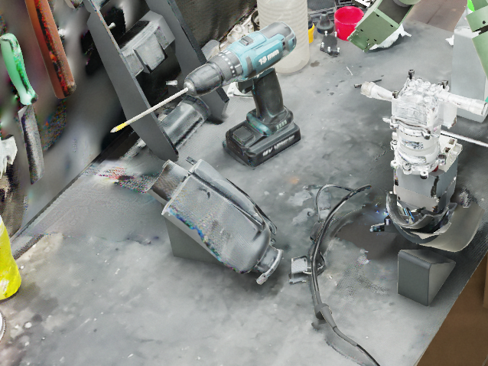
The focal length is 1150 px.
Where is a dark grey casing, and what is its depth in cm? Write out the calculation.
Pixel: (215, 227)
Opposite edges: (155, 181), (271, 273)
Size in the image = sqrt((271 - 155)^2 + (273 - 181)^2) = 148 px
Physical size ≈ 19.8 cm
Depth = focal length * physical size / size in the image = 1150 * 19.8 / 148 = 153.9 cm
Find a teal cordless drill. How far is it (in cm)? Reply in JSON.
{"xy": [271, 42], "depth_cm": 167.7}
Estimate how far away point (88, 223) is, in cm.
167.7
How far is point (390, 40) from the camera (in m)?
1.976
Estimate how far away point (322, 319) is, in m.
1.536
